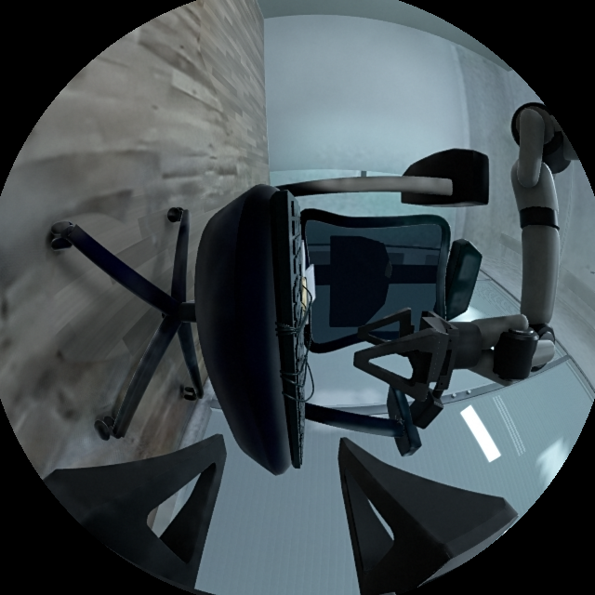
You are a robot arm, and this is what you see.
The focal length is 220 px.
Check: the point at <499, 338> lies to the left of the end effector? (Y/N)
N
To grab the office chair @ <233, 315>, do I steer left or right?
Going by the photo, left.
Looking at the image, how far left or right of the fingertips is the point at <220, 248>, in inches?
Estimate: 2.2 inches left.
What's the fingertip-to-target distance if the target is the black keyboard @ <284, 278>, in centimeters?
Close to 13.9 centimeters.
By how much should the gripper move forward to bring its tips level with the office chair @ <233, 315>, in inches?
3.0 inches.
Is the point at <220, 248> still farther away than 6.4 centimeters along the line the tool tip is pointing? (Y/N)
Y
